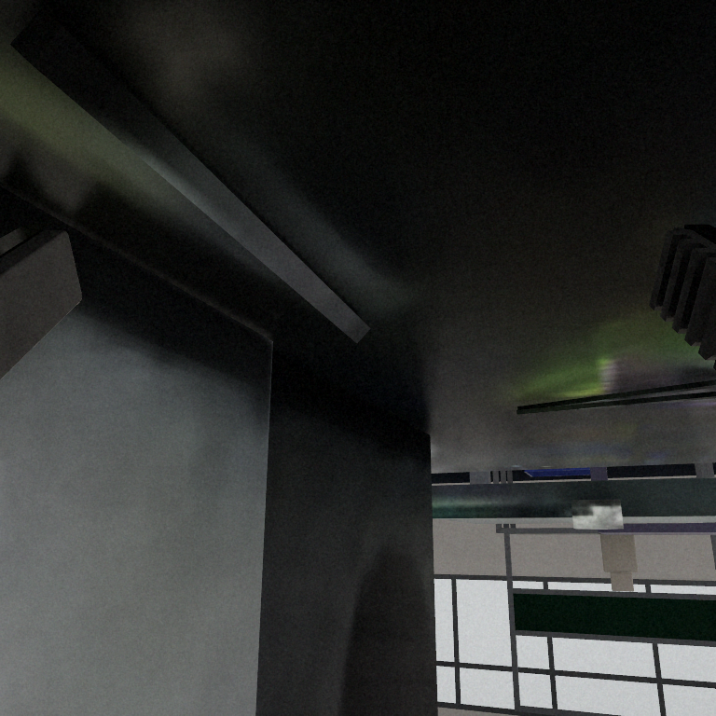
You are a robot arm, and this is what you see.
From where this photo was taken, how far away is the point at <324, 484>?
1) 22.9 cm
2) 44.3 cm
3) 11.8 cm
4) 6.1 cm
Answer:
1
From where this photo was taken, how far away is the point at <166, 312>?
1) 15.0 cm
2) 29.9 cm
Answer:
1
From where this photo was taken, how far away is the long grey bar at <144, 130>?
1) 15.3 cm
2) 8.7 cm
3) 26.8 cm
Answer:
2
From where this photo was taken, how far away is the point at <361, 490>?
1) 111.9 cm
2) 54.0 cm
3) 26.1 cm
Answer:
3
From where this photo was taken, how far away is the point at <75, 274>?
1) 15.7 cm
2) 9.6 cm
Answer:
2
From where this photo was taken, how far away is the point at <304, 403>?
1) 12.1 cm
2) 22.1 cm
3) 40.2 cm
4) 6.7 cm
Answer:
2
